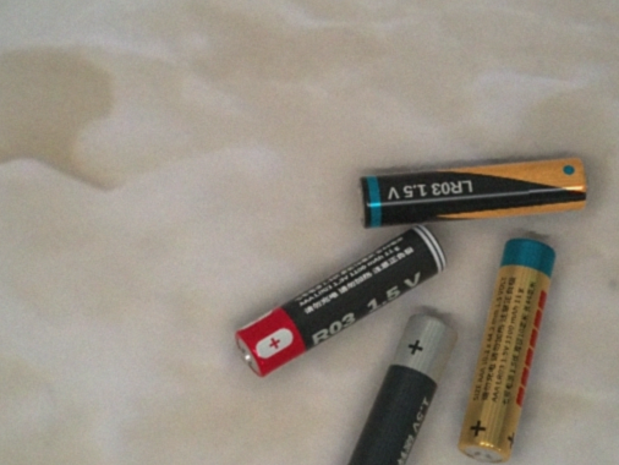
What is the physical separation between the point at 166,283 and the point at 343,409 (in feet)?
0.14

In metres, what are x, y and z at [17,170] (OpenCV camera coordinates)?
(-0.056, -0.012, 0.577)

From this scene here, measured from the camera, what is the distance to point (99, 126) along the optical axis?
1.908ft

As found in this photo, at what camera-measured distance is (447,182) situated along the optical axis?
0.57 meters

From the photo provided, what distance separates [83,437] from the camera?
56.0 centimetres

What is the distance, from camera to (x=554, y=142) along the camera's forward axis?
0.59 meters

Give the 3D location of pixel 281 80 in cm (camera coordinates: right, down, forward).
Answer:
(-0.5, -3.0, 58.8)

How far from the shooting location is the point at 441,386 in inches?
22.37

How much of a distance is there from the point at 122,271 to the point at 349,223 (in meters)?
0.04

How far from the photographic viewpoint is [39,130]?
1.904 ft

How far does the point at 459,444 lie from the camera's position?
1.831 ft

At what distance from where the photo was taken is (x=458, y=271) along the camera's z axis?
57.6 centimetres

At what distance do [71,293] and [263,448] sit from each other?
4.7cm

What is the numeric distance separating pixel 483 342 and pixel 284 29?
0.248 feet
